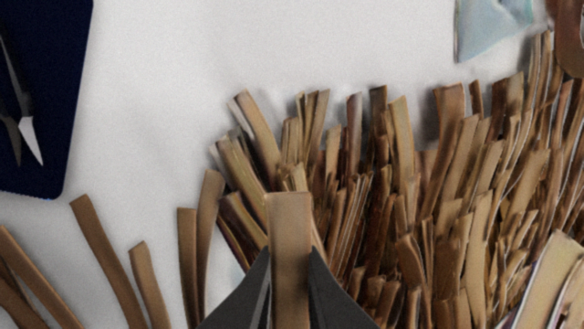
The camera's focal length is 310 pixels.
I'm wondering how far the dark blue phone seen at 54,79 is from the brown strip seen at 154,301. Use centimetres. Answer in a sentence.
The direct distance between the brown strip seen at 154,301 and the dark blue phone seen at 54,79 works out to 22.0 centimetres.

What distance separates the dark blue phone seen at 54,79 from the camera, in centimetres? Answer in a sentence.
Relative to the camera, the dark blue phone seen at 54,79 sits at a depth of 22.4 centimetres.

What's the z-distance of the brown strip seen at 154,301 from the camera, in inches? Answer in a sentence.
From where the picture was taken, the brown strip seen at 154,301 is about 12.3 inches away.

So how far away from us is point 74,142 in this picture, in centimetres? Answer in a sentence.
The depth of point 74,142 is 25.1 centimetres.

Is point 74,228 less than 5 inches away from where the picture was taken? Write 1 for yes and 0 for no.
0

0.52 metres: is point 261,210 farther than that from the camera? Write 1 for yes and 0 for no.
0

